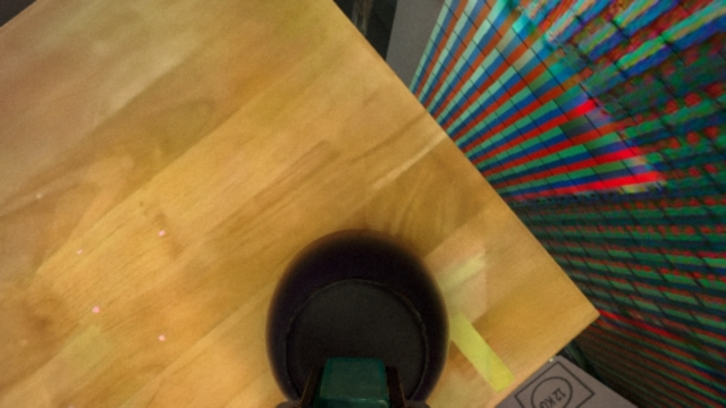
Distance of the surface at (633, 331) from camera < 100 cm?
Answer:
yep
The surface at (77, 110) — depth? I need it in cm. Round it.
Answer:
27 cm
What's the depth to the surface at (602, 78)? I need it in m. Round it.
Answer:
0.33 m
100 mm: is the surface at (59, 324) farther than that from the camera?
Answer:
yep
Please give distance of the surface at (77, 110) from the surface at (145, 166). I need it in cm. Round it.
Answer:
9 cm
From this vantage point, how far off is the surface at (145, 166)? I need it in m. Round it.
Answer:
0.27 m
